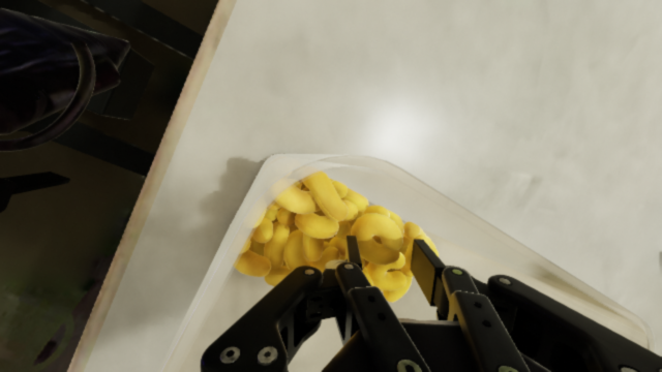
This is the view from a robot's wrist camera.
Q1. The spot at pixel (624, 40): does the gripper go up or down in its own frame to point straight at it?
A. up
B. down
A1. A

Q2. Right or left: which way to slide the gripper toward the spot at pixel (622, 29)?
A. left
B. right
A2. B

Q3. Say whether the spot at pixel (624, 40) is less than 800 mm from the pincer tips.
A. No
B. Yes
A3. B

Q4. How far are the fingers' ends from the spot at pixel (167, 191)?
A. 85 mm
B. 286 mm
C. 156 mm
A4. C

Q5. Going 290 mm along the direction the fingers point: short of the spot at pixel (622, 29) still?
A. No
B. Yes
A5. A

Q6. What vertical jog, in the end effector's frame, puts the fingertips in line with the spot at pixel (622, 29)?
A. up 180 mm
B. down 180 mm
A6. A

